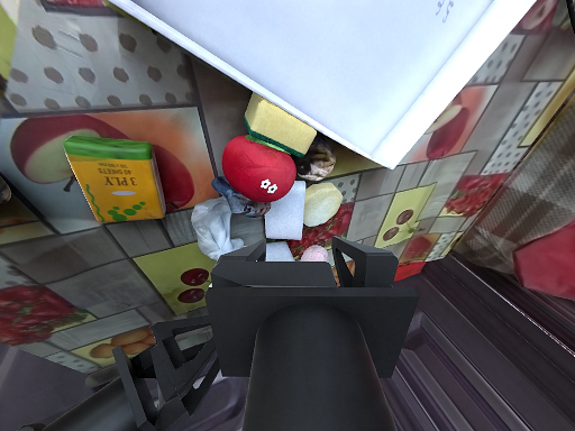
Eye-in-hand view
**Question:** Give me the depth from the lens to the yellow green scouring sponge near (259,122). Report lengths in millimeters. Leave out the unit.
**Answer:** 162

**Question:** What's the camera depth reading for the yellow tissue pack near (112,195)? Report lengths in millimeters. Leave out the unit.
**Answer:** 174

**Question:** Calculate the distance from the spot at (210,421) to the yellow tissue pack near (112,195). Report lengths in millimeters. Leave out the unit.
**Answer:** 664

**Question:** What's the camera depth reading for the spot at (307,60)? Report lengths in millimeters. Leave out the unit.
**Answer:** 181

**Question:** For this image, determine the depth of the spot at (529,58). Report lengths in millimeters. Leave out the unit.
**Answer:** 280

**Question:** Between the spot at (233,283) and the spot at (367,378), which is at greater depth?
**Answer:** spot at (233,283)

